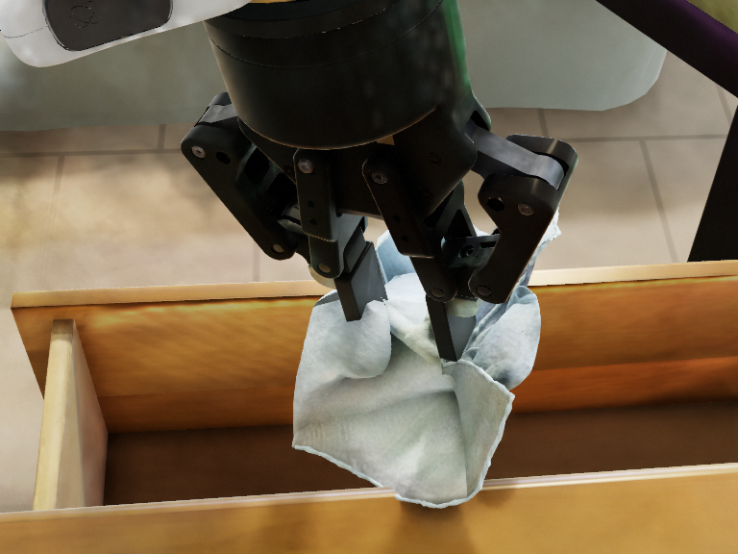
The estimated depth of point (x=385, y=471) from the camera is 18 inches.
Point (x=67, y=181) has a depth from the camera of 68 inches.
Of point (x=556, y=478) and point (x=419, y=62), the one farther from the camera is point (x=556, y=478).
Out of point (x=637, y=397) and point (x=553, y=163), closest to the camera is point (x=553, y=163).
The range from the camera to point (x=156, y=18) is 12 inches.
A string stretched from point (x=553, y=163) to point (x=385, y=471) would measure 6 inches.
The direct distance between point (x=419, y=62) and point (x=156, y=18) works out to 3 inches.
